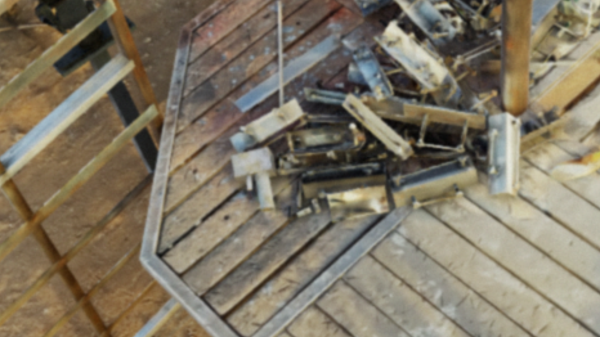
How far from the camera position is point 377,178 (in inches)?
78.94

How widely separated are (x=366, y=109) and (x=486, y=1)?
39.6cm

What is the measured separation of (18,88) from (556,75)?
1.082 metres

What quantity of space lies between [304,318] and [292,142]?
39.4cm

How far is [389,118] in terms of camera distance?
6.946ft

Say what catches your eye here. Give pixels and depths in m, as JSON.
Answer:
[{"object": "angle iron offcut", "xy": [379, 202], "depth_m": 2.005}]

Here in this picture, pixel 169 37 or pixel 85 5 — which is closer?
pixel 85 5

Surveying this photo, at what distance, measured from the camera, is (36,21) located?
11.614ft

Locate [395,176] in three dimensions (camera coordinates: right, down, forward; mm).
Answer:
(187, 16, 1974)

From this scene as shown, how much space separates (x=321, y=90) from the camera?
84.71 inches

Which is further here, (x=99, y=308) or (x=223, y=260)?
(x=99, y=308)

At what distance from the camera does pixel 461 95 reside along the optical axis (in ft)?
6.748

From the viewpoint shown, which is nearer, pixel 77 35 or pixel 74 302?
pixel 77 35

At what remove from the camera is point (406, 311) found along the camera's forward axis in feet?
6.085

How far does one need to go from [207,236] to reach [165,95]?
1288 mm

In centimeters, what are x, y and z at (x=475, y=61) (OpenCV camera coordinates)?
(37.9, -23.2, 217.9)

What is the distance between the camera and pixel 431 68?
2068 mm

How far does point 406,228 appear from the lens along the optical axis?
1.959m
